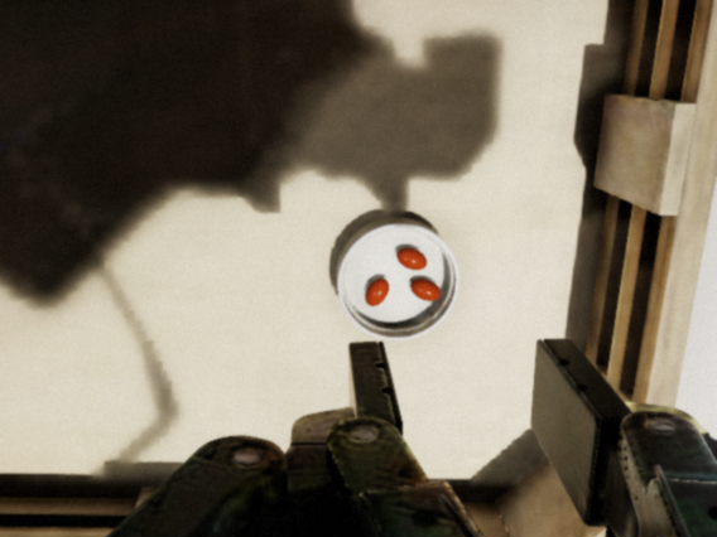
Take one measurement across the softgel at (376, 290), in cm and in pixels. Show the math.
Physical size ≈ 1.0 cm
Edge pixels: (369, 306), (383, 278)
Apparent size = sqrt((383 - 369)^2 + (306 - 278)^2) = 31 px
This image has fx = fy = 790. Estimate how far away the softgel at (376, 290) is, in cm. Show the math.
Depth = focal length * physical size / apparent size = 790 * 1.0 / 31 = 25.5 cm
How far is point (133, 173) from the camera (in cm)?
25.6
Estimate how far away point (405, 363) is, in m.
0.278
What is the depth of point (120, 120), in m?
0.251
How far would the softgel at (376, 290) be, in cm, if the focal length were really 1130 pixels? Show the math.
Depth = focal length * physical size / apparent size = 1130 * 1.0 / 31 = 36.5 cm
